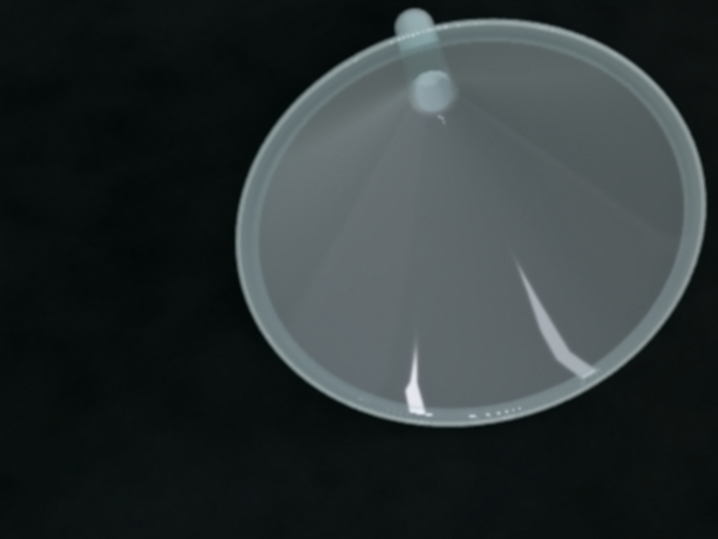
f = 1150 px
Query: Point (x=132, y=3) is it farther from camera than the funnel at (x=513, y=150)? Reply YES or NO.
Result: YES
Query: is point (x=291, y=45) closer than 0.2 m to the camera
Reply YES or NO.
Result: NO
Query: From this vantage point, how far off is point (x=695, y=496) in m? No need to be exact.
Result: Point (x=695, y=496) sits about 0.23 m away.
